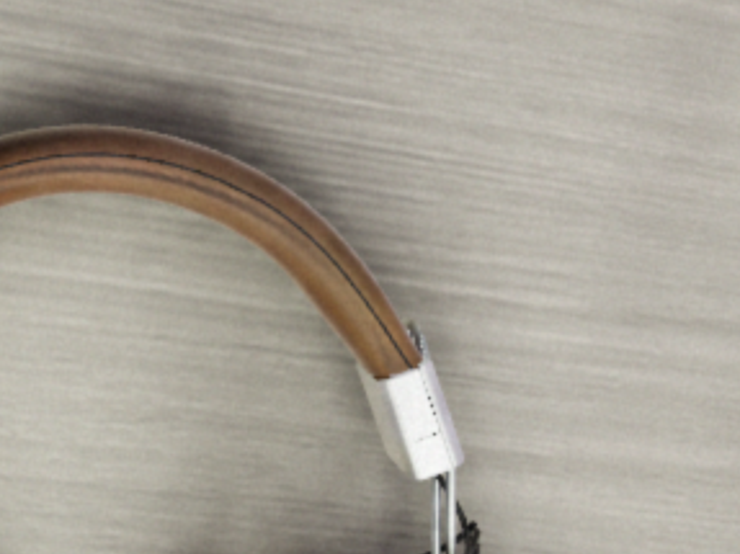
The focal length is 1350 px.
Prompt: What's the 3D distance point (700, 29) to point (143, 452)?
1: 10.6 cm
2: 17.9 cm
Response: 2

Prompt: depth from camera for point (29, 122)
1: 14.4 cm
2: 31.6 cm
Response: 2

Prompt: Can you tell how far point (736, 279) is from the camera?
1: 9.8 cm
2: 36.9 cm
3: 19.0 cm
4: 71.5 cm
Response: 2

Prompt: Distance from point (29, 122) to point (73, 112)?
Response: 1.1 cm.

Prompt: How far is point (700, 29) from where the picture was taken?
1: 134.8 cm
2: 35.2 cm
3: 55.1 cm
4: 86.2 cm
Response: 2

